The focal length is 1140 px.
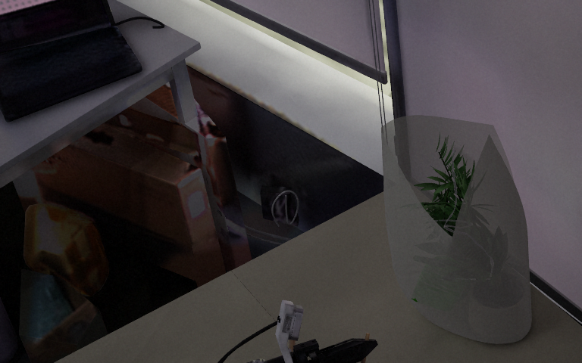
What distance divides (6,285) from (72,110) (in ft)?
2.462

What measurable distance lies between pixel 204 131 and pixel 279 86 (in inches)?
14.22

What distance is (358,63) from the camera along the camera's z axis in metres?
2.584

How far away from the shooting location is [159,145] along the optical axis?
123.22 inches

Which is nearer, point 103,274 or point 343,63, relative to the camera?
point 343,63

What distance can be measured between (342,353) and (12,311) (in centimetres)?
186.6

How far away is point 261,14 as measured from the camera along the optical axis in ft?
9.160

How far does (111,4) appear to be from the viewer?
299.7 cm

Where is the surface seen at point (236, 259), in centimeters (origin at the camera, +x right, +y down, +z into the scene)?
(-14.9, 21.6, 313.7)

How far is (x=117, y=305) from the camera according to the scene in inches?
120.42

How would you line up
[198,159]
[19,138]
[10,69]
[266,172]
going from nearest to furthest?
1. [19,138]
2. [10,69]
3. [198,159]
4. [266,172]

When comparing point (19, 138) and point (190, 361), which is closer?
point (190, 361)

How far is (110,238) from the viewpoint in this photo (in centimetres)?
321.2

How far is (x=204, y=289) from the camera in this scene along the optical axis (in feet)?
6.837

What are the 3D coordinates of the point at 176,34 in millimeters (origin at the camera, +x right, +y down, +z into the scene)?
(-287, -368, 2842)

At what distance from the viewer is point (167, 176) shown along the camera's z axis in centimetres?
287.2

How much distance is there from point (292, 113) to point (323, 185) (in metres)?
0.213
